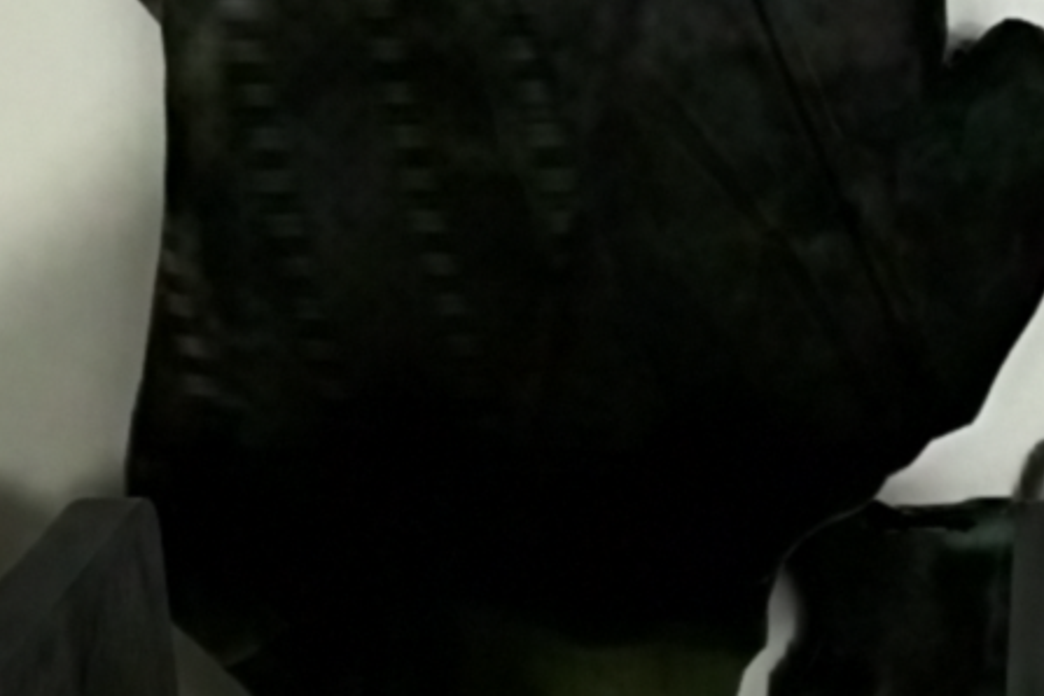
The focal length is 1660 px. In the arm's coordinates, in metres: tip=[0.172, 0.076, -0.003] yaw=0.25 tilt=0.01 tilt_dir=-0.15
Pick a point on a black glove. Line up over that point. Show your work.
Black glove: at (421, 258)
Where the gripper would land: (615, 323)
Error right in the picture ≈ -0.025 m
Error up in the picture ≈ 0.008 m
Picture right, in the arm's axes = (cos(yaw), sin(yaw)) = (cos(0.25), sin(0.25)) = (0.969, 0.247)
Picture up, in the arm's axes = (-sin(yaw), cos(yaw)) = (-0.247, 0.969)
Move = error right * picture right + error up * picture up = -0.025 * (0.969, 0.247) + 0.008 * (-0.247, 0.969) = (-0.026, 0.002) m
New position = tip + move = (0.172, 0.076) + (-0.026, 0.002) = (0.146, 0.078) m
Distance to move = sqrt((-0.026)^2 + 0.002^2) = 0.026 m
Lined up already (within 0.02 m)? 0.026 >= 0.02, so no
